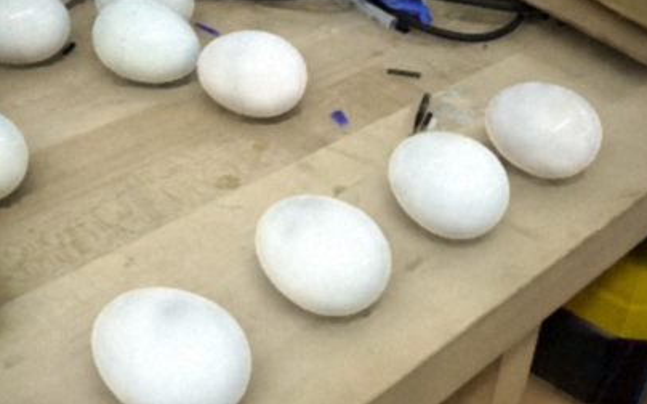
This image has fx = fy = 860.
Query: I'd like the distance from the camera to the surface at (x=53, y=10). Report lengths in cm. Reply in plain English.
Result: Roughly 49.9 cm.
Query: Work out how far the surface at (x=580, y=4) is from the white egg at (x=156, y=40). Report lengths in cm. Reply in plain English.
Result: Roughly 26.8 cm.
Query: Check whether the distance from the camera to the surface at (x=127, y=250) exceeds 20 cm. Write 1 for yes and 0 for no.
Result: 1
